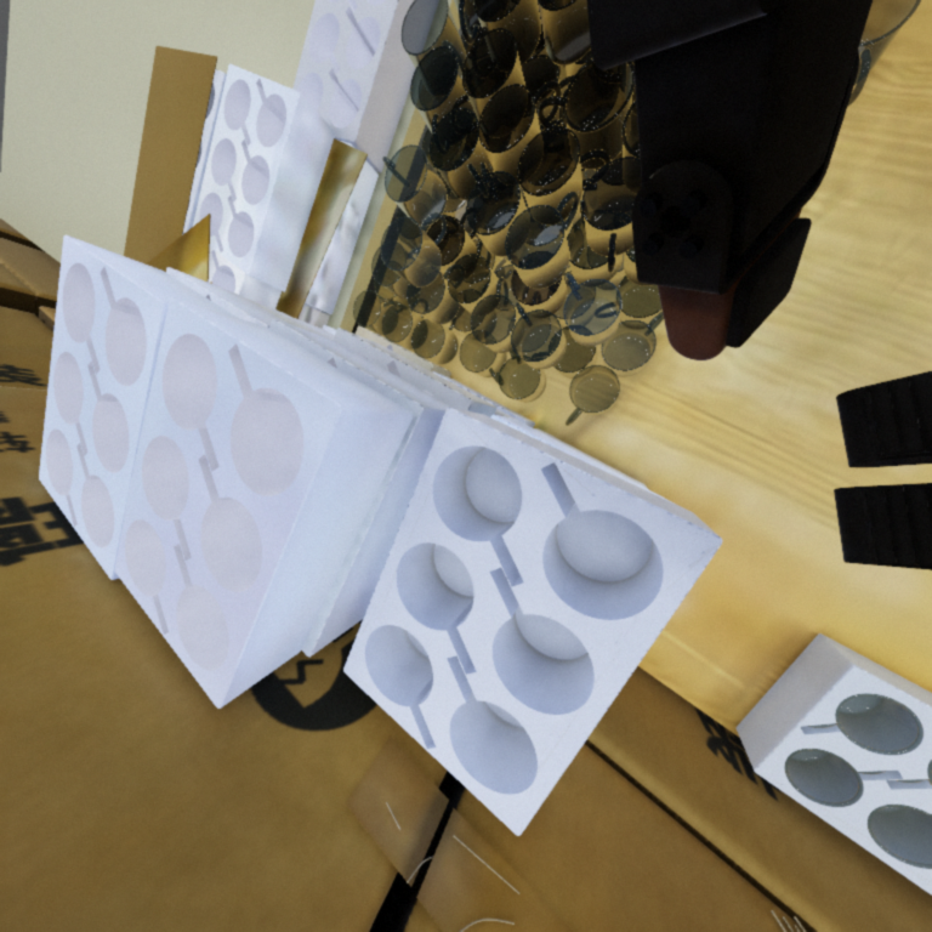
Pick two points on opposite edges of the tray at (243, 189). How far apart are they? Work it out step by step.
True span ≈ 16.5 cm
Opposite edges: (207, 162), (315, 196)
Apparent span = √((315 − 207)² + (196 − 162)²) = 113 px
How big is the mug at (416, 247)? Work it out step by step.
True span ≈ 6.7 cm
Opposite edges: (381, 243), (440, 251)
Apparent span = √((440 − 381)² + (251 − 243)²) = 60 px
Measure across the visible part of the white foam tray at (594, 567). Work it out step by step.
True span ≈ 14.9 cm
Opposite edges: (398, 531), (623, 686)
Apparent span = √((623 − 398)² + (686 − 531)²) = 273 px
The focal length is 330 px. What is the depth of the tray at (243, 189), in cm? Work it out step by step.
Depth = focal length × true span ÷ apparent span = 330 × 16.5 ÷ 113 = 48.2 cm
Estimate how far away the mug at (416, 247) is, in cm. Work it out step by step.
Depth = focal length × true span ÷ apparent span = 330 × 6.7 ÷ 60 = 36.9 cm
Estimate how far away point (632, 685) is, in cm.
40.1
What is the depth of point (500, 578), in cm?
19.6
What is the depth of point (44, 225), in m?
0.964
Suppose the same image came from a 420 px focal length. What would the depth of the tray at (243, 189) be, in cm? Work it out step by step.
Depth = focal length × true span ÷ apparent span = 420 × 16.5 ÷ 113 = 61.3 cm
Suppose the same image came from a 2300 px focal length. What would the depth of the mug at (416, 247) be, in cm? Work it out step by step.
Depth = focal length × true span ÷ apparent span = 2300 × 6.7 ÷ 60 = 256.8 cm
